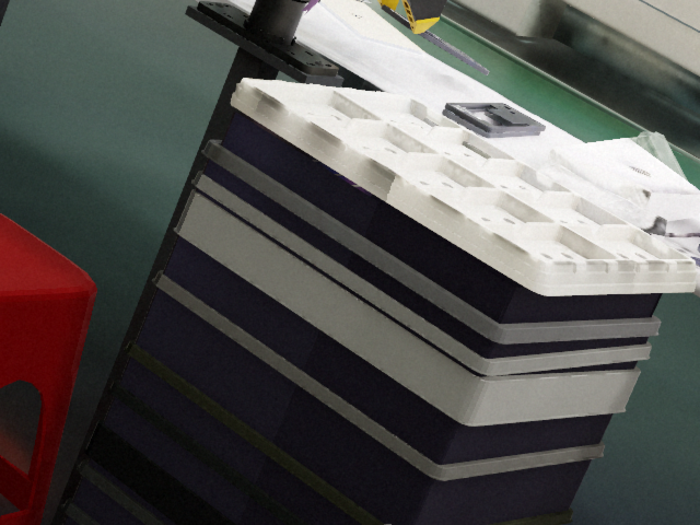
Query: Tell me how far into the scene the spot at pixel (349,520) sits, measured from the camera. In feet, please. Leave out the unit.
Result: 9
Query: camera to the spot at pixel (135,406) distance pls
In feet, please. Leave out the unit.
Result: 10
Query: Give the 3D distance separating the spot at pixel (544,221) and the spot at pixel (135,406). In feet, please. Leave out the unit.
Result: 2
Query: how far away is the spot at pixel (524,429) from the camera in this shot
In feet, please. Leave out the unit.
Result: 9
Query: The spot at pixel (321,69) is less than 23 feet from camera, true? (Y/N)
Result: Y
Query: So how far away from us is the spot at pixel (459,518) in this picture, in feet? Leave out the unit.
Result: 9
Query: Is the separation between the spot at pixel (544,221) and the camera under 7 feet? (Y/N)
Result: N
